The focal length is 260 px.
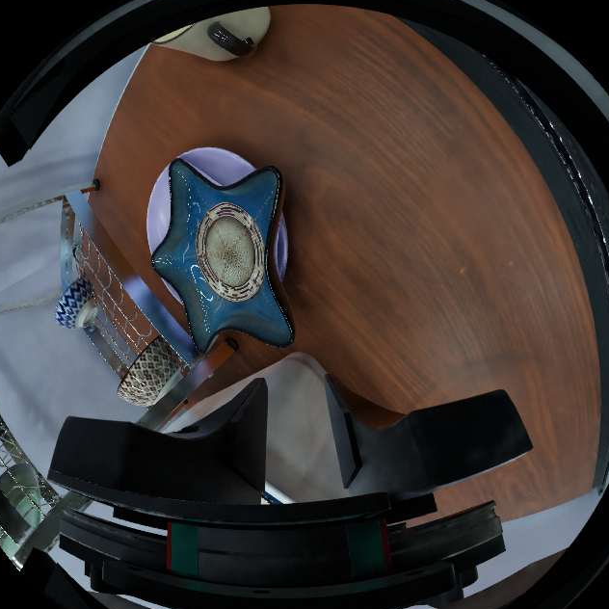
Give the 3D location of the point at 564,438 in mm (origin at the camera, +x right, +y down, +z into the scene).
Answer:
(373, 180, 202)

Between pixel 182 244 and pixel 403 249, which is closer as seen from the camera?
pixel 403 249

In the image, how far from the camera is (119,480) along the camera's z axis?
26 mm

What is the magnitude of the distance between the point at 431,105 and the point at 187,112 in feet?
0.828

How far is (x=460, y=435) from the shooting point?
0.100ft

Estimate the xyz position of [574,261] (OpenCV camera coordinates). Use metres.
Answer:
(0.244, -0.048, 0.144)

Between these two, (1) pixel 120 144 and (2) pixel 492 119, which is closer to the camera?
(2) pixel 492 119

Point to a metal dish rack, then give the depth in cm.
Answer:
(156, 316), 28.7 cm

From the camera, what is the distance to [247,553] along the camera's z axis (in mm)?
20

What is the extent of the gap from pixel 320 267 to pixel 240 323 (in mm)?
95

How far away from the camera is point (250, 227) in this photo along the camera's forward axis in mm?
233

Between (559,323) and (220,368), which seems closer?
(559,323)

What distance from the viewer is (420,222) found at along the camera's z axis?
199 mm

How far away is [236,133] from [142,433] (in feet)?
0.897

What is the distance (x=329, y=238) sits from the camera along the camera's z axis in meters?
0.237

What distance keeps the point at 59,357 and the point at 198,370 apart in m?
0.406

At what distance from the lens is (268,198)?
201 mm

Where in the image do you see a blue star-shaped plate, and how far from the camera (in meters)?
[232, 250], 0.256 meters

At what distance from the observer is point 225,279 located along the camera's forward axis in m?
0.275
